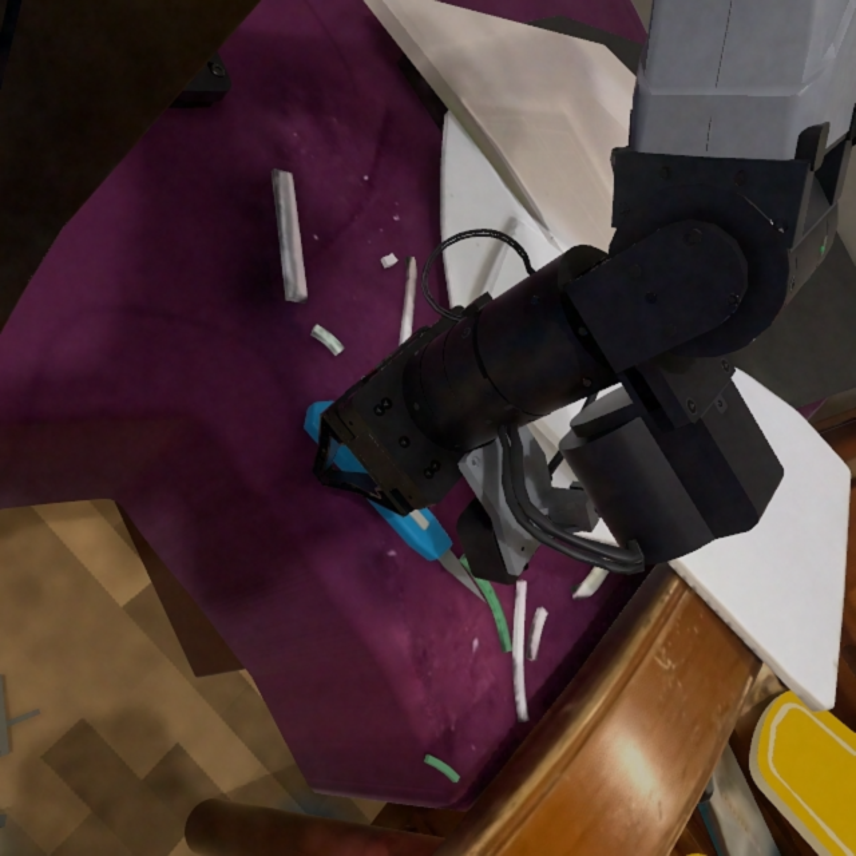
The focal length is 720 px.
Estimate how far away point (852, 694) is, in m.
0.825
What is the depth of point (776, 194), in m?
0.200
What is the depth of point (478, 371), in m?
0.304
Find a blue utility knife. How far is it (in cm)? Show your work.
Position in the image: (409, 528)
Edge pixels: (422, 555), (446, 533)
Size in pixels = √((446 − 422)² + (555 − 533)²) = 33 px
True size ≈ 2.2 cm
Distance from the camera = focal length × true size ÷ size in pixels = 720 × 2.2 ÷ 33 = 48.0 cm
